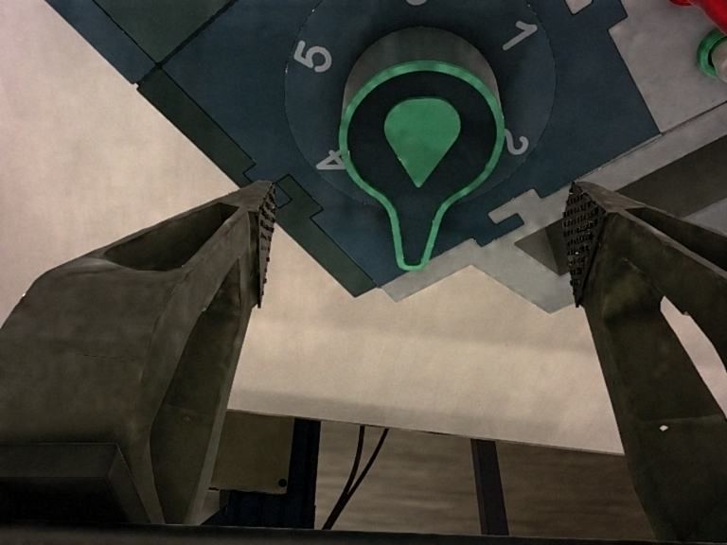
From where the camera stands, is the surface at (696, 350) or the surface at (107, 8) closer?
Of the surface at (107, 8) and the surface at (696, 350), the one nearer the lens is the surface at (107, 8).

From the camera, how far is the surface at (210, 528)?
The range from the camera to the surface at (210, 528) is 7.3 cm.

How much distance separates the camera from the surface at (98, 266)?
Measured from the camera, the surface at (98, 266) is 9.3 cm away.

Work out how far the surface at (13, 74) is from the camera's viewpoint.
The z-distance from the camera to the surface at (13, 74) is 26.7 cm.

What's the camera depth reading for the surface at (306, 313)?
In this image, the depth of the surface at (306, 313) is roughly 35.8 cm.

